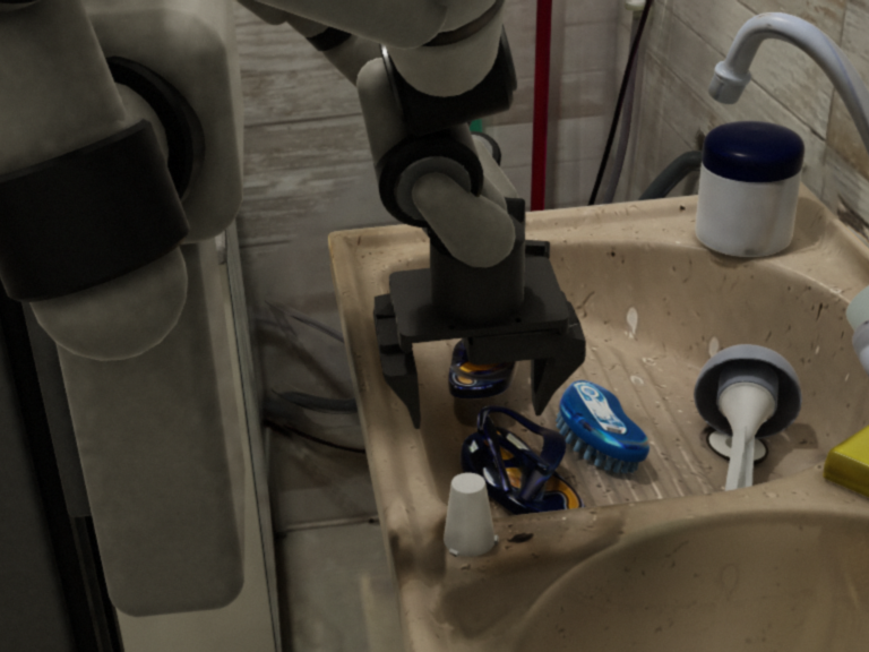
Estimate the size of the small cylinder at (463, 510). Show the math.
True span ≈ 5.8 cm
Edges: (455, 476), (475, 555)
Span in pixels = √((475 − 455)² + (555 − 476)²) = 81 px
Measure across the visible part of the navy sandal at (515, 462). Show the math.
True span ≈ 10.7 cm
Edges: (466, 439), (578, 493)
Span in pixels = √((578 − 466)² + (493 − 439)²) = 124 px
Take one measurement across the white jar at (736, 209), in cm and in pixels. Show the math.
True span ≈ 9.5 cm
Edges: (697, 206), (795, 215)
Span in pixels = √((795 − 697)² + (215 − 206)²) = 98 px
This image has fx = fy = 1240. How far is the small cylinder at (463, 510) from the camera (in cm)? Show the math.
Depth = focal length × true span ÷ span in pixels = 1240 × 5.8 ÷ 81 = 88.8 cm
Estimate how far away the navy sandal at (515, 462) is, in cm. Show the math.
Depth = focal length × true span ÷ span in pixels = 1240 × 10.7 ÷ 124 = 107.0 cm
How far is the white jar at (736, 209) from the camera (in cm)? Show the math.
Depth = focal length × true span ÷ span in pixels = 1240 × 9.5 ÷ 98 = 120.2 cm
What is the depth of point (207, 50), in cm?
64.5
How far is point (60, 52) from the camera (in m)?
0.57
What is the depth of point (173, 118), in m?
0.64
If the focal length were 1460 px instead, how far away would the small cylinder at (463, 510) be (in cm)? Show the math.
Depth = focal length × true span ÷ span in pixels = 1460 × 5.8 ÷ 81 = 104.5 cm
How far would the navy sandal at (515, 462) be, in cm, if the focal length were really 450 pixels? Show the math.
Depth = focal length × true span ÷ span in pixels = 450 × 10.7 ÷ 124 = 38.8 cm
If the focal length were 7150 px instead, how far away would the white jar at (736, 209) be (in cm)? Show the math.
Depth = focal length × true span ÷ span in pixels = 7150 × 9.5 ÷ 98 = 693.1 cm
